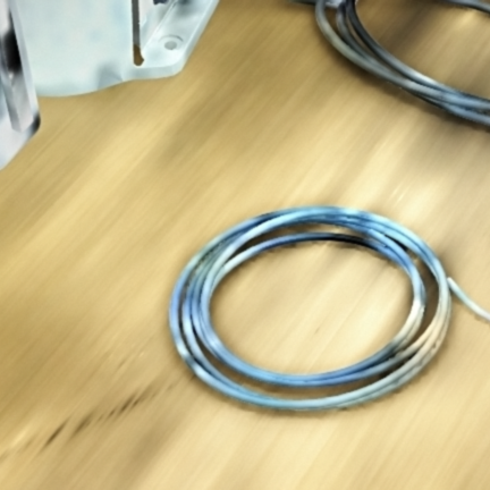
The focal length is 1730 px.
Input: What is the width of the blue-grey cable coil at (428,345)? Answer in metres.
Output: That'd be about 0.161 m.
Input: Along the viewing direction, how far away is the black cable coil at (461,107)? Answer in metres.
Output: 1.107 m.
